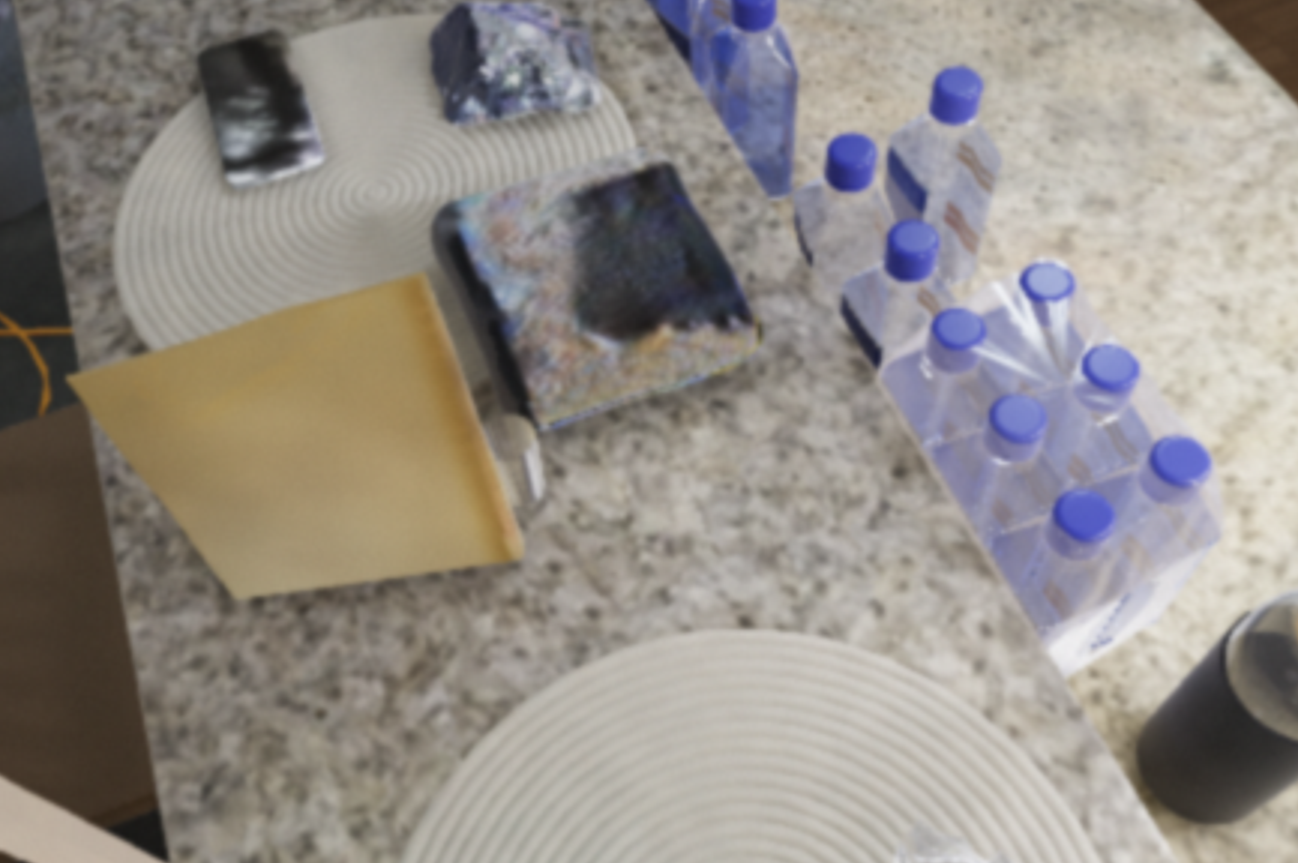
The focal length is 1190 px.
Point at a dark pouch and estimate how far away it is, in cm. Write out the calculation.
Location: (559, 265)
Endpoints: (468, 326), (719, 242)
Apparent size = sqrt((719 - 468)^2 + (326 - 242)^2) = 265 px
Real size ≈ 15.9 cm
Depth = focal length * real size / apparent size = 1190 * 15.9 / 265 = 71.4 cm
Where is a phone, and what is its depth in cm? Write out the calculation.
Location: (238, 97)
Endpoints: (213, 122), (305, 94)
Apparent size = sqrt((305 - 213)^2 + (122 - 94)^2) = 96 px
Real size ≈ 6.8 cm
Depth = focal length * real size / apparent size = 1190 * 6.8 / 96 = 84.3 cm
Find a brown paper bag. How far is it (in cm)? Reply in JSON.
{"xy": [322, 435], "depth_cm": 57.8}
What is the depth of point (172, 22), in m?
0.93
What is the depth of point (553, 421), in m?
0.69
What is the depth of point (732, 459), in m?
0.69
